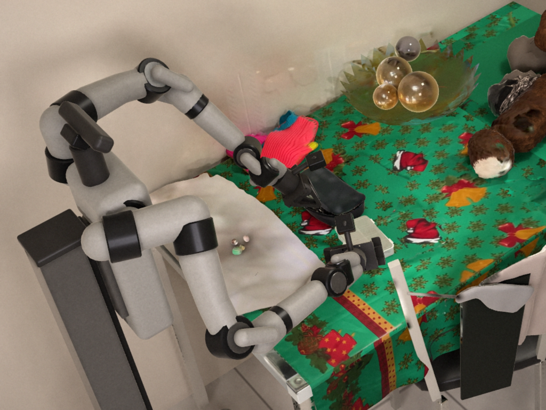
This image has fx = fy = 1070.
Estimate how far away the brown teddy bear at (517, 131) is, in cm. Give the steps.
Real span ≈ 12.5 cm
Endpoints: (501, 113), (533, 148)
Span in the image = √((533 − 501)² + (148 − 113)²) = 47 px
Distance from the camera = focal length × real span / span in the image = 1070 × 12.5 / 47 = 284.6 cm
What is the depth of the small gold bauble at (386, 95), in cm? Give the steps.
Real span ≈ 7.2 cm
Endpoints: (386, 83), (386, 109)
Span in the image = 109 − 83 = 26 px
Distance from the camera = focal length × real span / span in the image = 1070 × 7.2 / 26 = 296.3 cm
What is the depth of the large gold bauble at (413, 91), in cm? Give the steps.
Real span ≈ 11.3 cm
Endpoints: (397, 91), (438, 91)
Span in the image = 438 − 397 = 41 px
Distance from the camera = focal length × real span / span in the image = 1070 × 11.3 / 41 = 294.9 cm
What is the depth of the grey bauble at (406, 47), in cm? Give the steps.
Real span ≈ 7.5 cm
Endpoints: (396, 42), (419, 54)
Span in the image = √((419 − 396)² + (54 − 42)²) = 26 px
Distance from the camera = focal length × real span / span in the image = 1070 × 7.5 / 26 = 308.7 cm
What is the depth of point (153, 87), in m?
2.366
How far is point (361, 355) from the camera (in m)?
2.381
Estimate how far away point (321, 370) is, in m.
2.356
